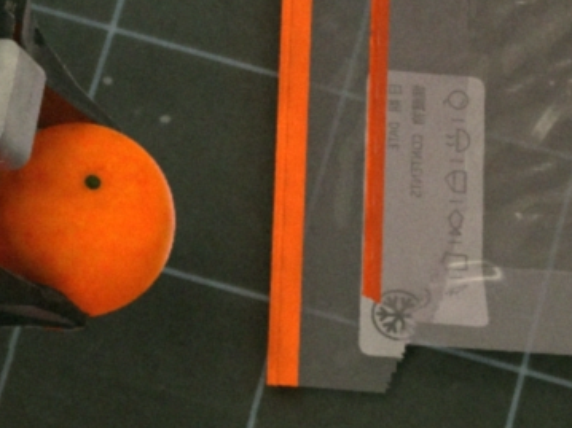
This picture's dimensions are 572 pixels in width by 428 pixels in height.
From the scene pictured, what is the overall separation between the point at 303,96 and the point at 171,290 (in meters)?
0.108

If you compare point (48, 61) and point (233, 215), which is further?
point (233, 215)

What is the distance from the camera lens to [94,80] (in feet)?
5.181

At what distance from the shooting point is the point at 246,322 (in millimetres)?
1543

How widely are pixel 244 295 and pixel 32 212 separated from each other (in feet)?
0.637

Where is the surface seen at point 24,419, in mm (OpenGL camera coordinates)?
(-113, -89, -1519)

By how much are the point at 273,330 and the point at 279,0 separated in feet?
0.536

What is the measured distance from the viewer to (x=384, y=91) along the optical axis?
1448 millimetres

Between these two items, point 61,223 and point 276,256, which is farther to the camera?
point 276,256

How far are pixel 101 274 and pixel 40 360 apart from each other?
0.521ft

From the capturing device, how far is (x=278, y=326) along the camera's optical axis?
1533 mm

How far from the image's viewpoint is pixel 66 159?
1.383m

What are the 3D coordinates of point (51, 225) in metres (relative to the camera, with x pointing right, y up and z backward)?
(-0.092, -0.004, -1.373)

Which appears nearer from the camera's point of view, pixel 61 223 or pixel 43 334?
pixel 61 223

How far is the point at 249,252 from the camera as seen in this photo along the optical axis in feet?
5.102

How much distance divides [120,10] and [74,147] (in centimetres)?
21.6

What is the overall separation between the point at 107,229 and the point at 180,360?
0.171 meters

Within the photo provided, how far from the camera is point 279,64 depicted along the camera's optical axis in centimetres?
158.9

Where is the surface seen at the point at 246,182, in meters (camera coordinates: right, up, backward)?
(-0.018, 0.014, -1.567)

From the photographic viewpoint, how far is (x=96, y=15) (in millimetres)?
1591

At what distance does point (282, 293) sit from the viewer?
1539mm
